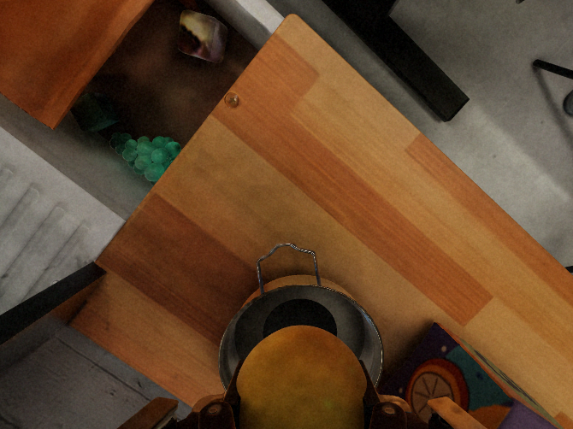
From where the picture was taken, the dark green block at (98, 112) is about 257 mm away.
The small mottled block at (199, 39) appears at a camera distance of 227 mm.
The distance from the camera to the surface at (301, 211) is 194 mm.
The surface at (114, 381) lies at roughly 202 mm from the camera.
The distance from the dark green block at (98, 112) to the small mottled block at (199, 39) is 106 mm.
